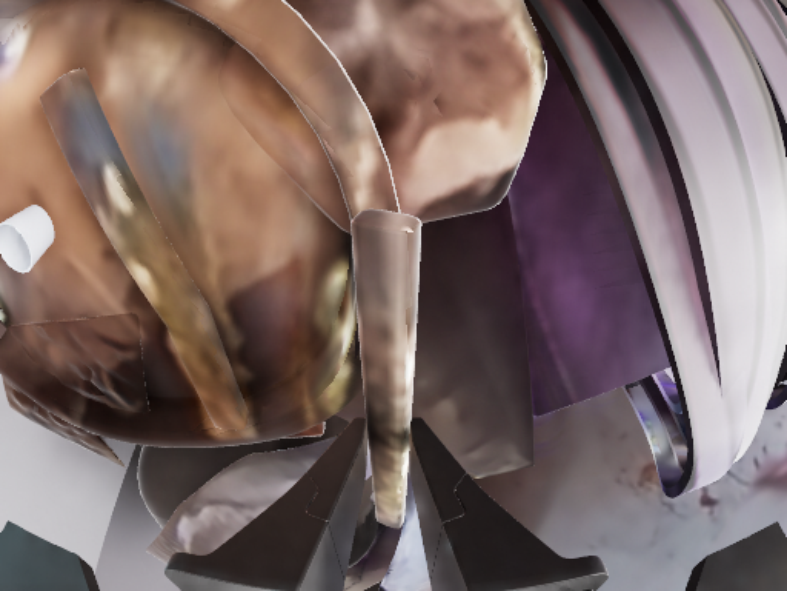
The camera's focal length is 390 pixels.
1. For a straight-on approach to the small white hollow cylinder at (x=26, y=250), what lateral and vertical repositioning does the gripper need first in millimeters? Return JSON. Use signs: + is right and down.
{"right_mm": -146, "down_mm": -63}
2. Tell me how far into the scene the small white hollow cylinder at (x=26, y=250) sits, measured from the camera. Use millimeters. Return JSON.
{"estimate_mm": 109}
